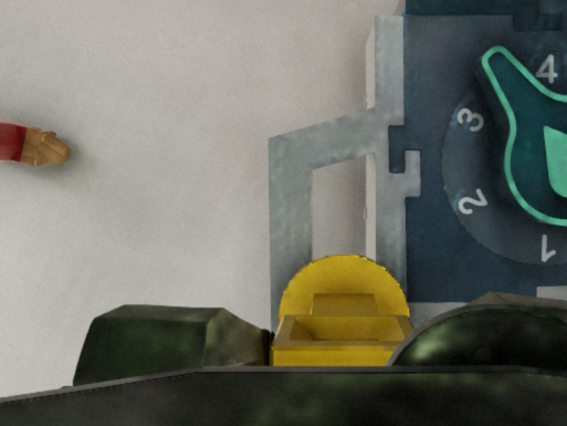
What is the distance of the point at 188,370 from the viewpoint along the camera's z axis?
3.05 inches

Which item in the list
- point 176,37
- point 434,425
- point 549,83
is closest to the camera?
point 434,425

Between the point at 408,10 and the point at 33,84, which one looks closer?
the point at 408,10

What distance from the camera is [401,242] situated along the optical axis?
0.796 feet

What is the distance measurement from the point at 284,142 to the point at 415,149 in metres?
0.046

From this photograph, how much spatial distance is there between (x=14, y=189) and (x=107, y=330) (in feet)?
0.807

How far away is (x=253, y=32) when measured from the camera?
328 mm

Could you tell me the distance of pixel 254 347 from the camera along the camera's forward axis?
6.27 inches

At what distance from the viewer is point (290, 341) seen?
165mm

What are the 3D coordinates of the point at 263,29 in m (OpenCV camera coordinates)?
(-0.009, -0.086, 0.328)

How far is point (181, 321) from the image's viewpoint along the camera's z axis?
0.120m

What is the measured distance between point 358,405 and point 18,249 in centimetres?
30.1

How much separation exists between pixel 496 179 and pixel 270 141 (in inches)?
3.10

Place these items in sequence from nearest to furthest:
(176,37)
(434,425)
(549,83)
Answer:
(434,425) → (549,83) → (176,37)

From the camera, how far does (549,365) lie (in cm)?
8.5

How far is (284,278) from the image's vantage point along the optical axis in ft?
0.809

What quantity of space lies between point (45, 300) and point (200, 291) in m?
0.075

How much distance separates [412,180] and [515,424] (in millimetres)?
172

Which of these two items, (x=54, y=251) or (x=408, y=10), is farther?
(x=54, y=251)

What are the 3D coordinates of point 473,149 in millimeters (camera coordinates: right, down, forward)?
(66, -22, 238)

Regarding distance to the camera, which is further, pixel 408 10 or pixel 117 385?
pixel 408 10

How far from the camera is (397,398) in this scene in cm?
7.4

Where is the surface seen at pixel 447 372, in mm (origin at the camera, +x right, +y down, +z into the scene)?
(18, 17, 73)
